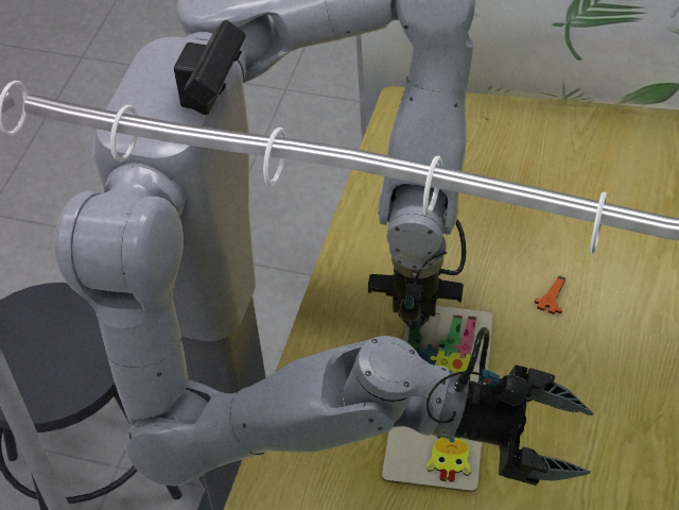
Of the surface at (558, 154) and the surface at (296, 266), the more distant from the viewpoint is the surface at (296, 266).
In this image, the depth of the surface at (372, 425) is roughly one hundred forty-four centimetres.
The distance from the camera to the surface at (560, 436) is one hundred eighty-seven centimetres.
